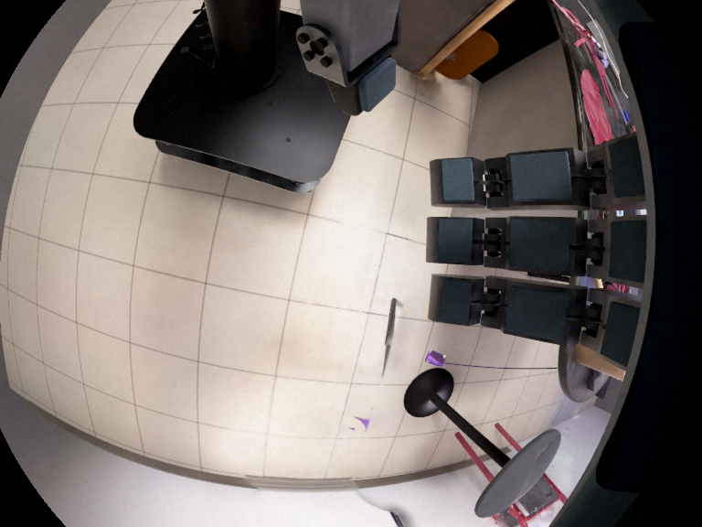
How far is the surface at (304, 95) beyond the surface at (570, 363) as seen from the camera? about 0.22 metres
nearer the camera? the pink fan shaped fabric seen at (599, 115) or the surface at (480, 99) the pink fan shaped fabric seen at (599, 115)
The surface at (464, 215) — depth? about 1.13 metres
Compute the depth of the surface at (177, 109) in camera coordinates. about 0.55 metres
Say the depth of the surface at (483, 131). about 1.13 metres
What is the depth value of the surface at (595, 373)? about 0.45 metres
